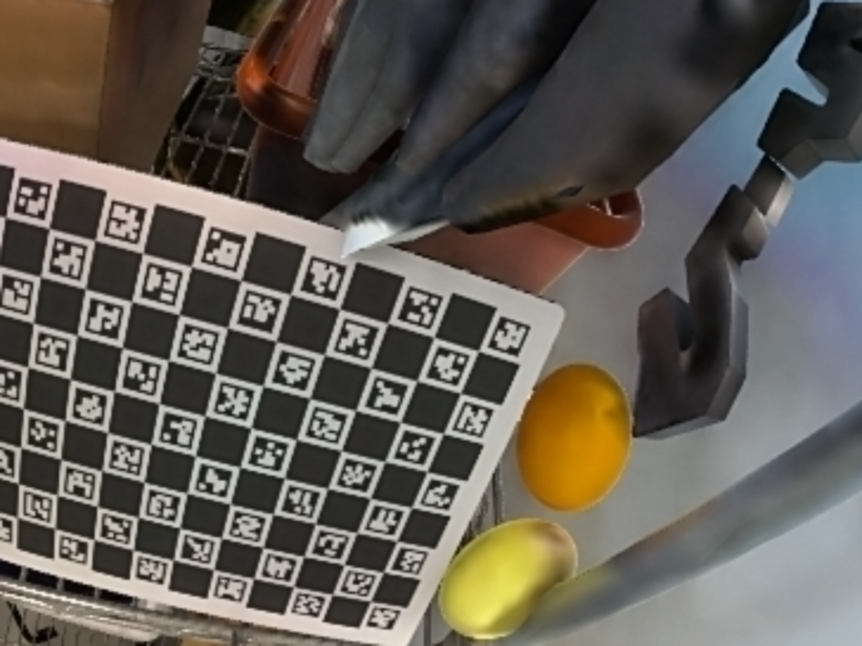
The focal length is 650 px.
Please report the distance between the lens and the toy orange. A rough figure will do. Answer: Around 12 in.
Would the yellow toy fruit make it through a 3 in-wide passage? (Y/N) Answer: Y
Can you tell me whether the checkered calibration board at (145, 337) or the yellow toy fruit is closer to the camera? Answer: The checkered calibration board, it seems.
